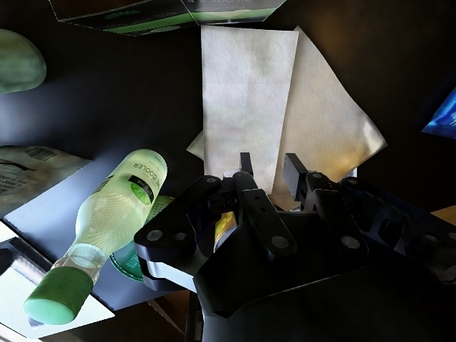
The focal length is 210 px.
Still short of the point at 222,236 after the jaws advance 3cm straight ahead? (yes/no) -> no
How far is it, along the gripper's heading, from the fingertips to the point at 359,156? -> 7.5cm
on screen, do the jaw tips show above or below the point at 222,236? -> above
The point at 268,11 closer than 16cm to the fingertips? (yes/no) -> yes
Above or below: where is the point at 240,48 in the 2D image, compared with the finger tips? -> above
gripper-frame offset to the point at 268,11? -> left 0.4cm / up 10.3cm / forward 1.8cm
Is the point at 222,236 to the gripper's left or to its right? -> left
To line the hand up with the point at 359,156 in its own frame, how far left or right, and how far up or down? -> right 12.4cm / down 2.6cm
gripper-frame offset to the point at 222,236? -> left 3.7cm / down 9.5cm / forward 1.6cm
